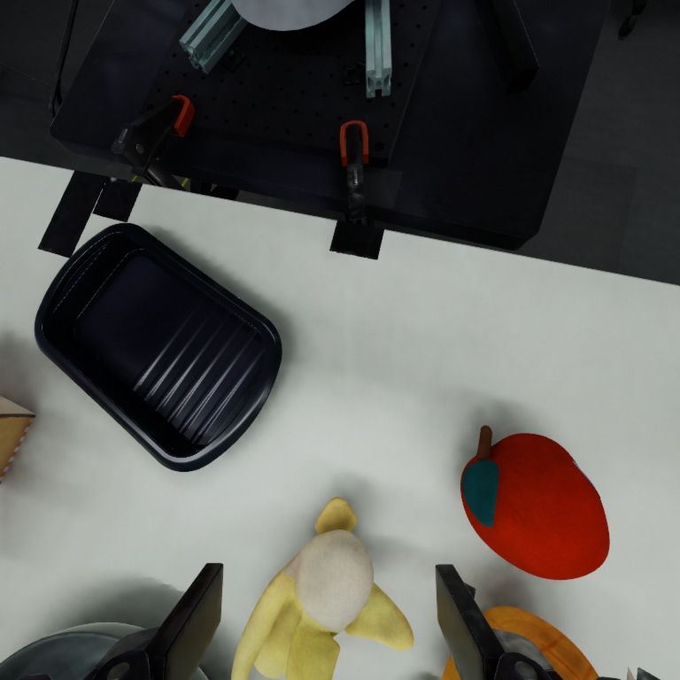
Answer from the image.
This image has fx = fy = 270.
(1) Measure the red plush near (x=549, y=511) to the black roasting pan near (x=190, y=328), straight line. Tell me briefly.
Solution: I'd say 31.4 centimetres.
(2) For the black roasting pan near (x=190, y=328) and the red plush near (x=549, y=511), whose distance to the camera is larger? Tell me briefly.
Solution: The more distant is the black roasting pan.
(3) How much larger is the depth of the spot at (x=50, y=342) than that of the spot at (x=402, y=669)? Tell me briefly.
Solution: Around 5.0 centimetres deeper.
